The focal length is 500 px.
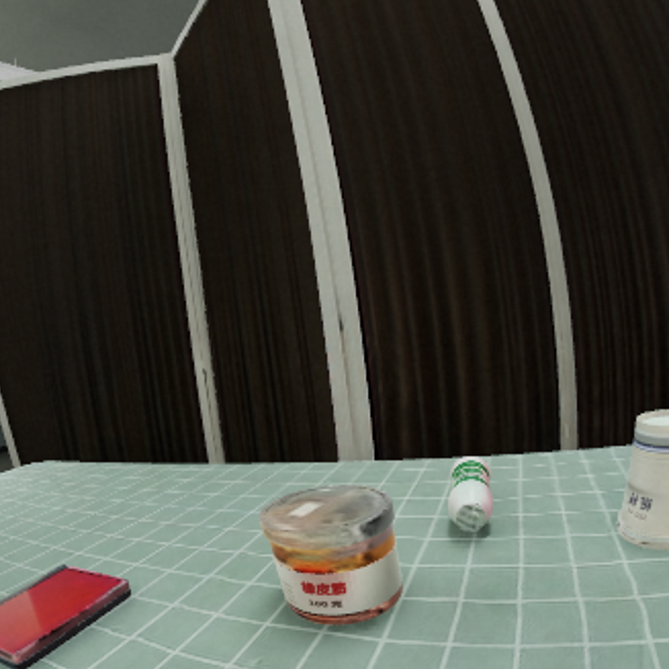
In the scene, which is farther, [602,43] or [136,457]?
[136,457]

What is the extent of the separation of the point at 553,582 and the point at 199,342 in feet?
3.50

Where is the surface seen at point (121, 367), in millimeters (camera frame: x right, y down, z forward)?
(-525, 76, 1161)

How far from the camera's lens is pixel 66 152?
1.12m

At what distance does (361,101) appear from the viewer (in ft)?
2.65

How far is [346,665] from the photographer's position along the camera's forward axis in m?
0.22

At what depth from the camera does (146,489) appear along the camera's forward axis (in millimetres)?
604

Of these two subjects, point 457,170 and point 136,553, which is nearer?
point 136,553

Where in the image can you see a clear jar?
(369,580)

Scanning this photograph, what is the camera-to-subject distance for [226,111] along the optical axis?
984 millimetres

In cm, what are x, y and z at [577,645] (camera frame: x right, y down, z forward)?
(13.4, 15.5, 20.6)

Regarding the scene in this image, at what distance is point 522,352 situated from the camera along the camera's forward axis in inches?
39.06

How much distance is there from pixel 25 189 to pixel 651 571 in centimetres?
140.1

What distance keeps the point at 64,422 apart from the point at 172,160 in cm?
73.1

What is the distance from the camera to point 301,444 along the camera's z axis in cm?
88.7

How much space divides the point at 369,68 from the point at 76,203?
0.79m

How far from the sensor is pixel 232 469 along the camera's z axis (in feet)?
2.20

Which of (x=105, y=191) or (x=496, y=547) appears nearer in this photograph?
(x=496, y=547)
